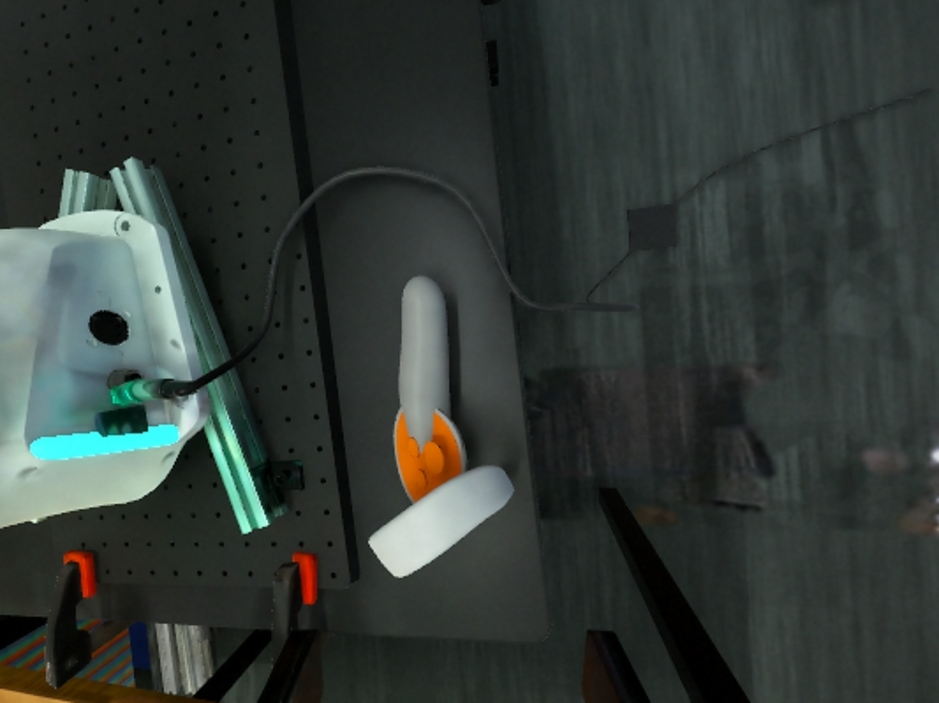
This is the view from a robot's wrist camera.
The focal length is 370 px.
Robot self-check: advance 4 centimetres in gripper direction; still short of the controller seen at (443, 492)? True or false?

true

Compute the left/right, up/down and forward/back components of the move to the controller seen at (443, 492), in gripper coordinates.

left 0.3 centimetres, down 1.1 centimetres, forward 9.0 centimetres

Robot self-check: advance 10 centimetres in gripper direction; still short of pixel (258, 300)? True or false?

true

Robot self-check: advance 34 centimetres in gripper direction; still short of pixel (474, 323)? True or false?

false

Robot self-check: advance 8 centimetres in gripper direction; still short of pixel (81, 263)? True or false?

true

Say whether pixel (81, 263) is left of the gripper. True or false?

true

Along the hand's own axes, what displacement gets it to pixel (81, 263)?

left 23.2 centimetres, up 11.3 centimetres, forward 14.8 centimetres

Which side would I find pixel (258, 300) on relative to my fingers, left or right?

left

